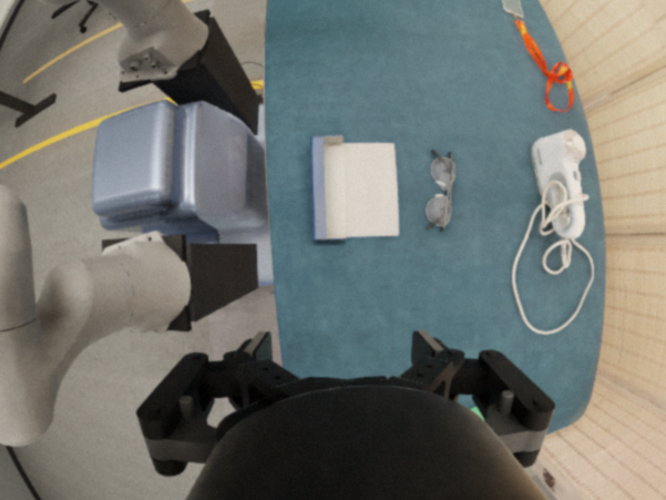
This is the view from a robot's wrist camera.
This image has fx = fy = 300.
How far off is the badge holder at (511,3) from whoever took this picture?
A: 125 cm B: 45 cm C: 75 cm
B: 45 cm
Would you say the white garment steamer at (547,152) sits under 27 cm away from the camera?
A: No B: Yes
A: No
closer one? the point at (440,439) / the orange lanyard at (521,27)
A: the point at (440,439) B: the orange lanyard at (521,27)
A: the point at (440,439)
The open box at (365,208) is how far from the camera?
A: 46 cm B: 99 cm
A: 46 cm
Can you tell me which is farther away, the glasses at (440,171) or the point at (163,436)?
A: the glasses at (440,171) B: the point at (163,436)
A: the glasses at (440,171)
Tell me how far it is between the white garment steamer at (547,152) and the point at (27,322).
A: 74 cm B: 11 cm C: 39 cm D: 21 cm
A: 74 cm
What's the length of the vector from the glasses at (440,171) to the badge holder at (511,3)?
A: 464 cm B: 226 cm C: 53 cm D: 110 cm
C: 53 cm
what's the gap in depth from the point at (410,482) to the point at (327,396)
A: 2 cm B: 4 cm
A: 2 cm
